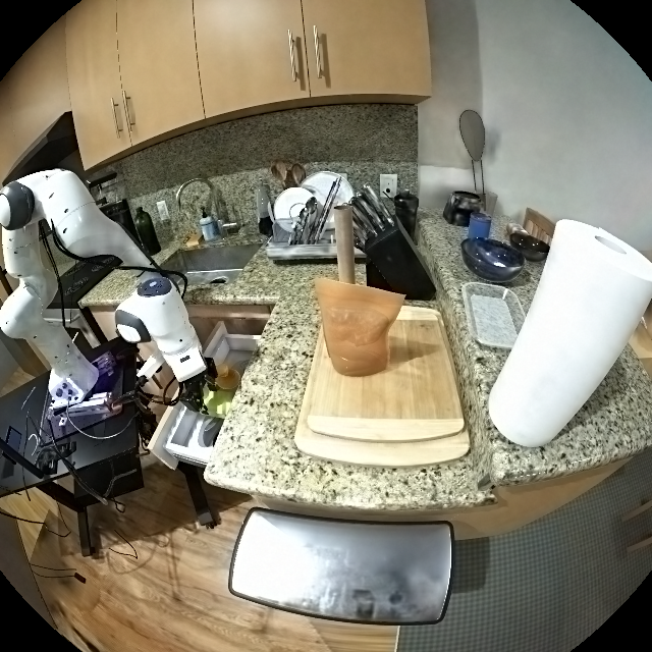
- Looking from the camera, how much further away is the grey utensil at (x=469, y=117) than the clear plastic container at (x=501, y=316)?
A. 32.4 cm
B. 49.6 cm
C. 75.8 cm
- A. 32.4 cm
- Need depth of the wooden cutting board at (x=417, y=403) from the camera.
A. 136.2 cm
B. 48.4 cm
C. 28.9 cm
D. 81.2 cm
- B. 48.4 cm
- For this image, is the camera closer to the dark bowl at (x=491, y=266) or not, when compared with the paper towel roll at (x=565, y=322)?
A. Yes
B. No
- B. No
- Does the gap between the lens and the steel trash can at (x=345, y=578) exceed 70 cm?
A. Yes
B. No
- B. No
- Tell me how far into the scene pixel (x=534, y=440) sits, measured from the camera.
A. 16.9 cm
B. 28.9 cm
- B. 28.9 cm
